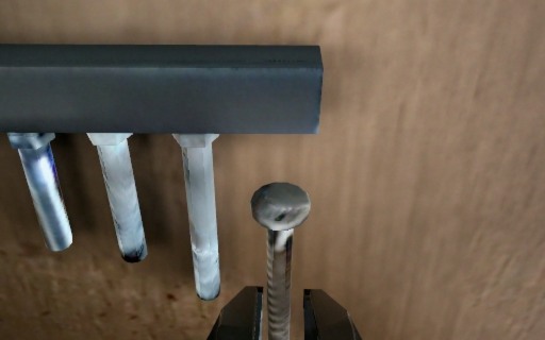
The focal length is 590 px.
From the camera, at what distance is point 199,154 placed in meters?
0.146

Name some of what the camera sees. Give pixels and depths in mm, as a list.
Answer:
- grey metal bar [195,91]: 130 mm
- long screw [270,213]: 125 mm

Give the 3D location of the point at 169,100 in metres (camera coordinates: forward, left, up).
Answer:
(0.131, 0.023, 0.015)

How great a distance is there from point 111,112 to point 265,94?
0.115 feet

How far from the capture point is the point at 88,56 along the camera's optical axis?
130 millimetres

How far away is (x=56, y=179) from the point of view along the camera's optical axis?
155 millimetres

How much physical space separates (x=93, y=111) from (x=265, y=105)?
0.039m

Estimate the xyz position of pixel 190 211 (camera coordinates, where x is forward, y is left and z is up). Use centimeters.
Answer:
(15.9, 2.2, -1.1)

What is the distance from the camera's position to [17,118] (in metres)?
0.134

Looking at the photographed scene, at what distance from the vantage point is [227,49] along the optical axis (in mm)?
133

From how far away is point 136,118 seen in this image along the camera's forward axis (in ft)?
0.440

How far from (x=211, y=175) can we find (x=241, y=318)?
0.041 m

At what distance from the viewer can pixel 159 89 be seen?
129mm

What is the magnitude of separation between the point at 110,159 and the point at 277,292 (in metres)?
0.053

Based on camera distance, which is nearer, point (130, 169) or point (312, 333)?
point (312, 333)

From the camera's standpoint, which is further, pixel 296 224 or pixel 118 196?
pixel 118 196

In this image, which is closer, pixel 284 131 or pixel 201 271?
pixel 284 131

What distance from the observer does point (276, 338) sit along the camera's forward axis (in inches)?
6.12
